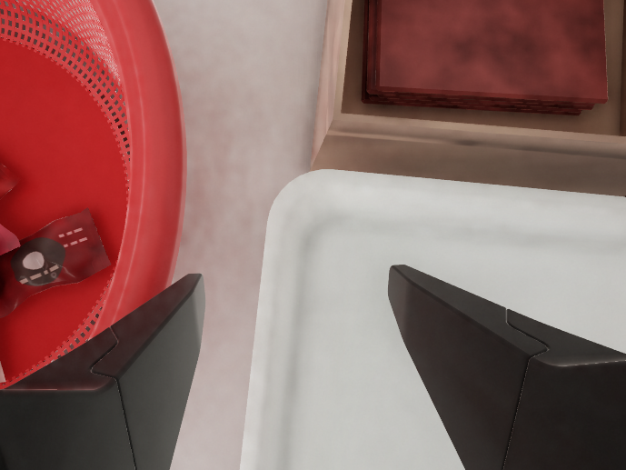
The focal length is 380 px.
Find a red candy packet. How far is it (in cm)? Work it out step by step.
Position in the image: (74, 262)
Endpoints: (29, 236), (52, 287)
Size in the image = √((52 - 29)² + (287 - 236)²) = 56 px
True size ≈ 3.3 cm
Depth = focal length · true size / size in the image = 380 · 3.3 / 56 = 22.4 cm
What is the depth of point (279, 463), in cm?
15.0
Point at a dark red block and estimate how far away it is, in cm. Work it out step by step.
Position in the image: (464, 42)
Endpoints: (363, 26), (604, 40)
Size in the image = √((604 - 363)² + (40 - 26)²) = 241 px
True size ≈ 14.7 cm
Depth = focal length · true size / size in the image = 380 · 14.7 / 241 = 23.2 cm
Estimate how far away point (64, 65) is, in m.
0.248
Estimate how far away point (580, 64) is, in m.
0.231
